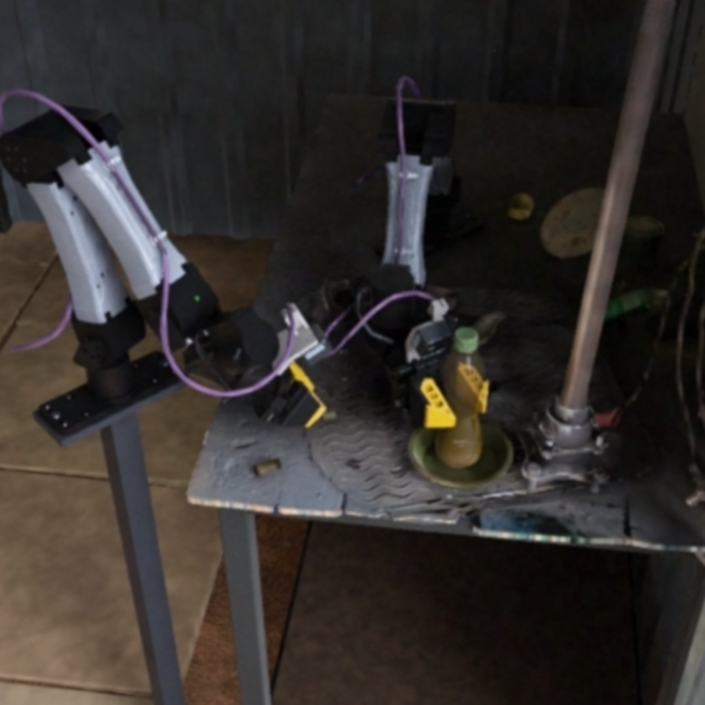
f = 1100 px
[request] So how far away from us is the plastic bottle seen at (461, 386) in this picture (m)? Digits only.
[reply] 1.33
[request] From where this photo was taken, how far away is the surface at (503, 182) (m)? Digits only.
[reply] 2.03
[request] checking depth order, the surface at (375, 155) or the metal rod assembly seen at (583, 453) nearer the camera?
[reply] metal rod assembly seen at (583, 453)
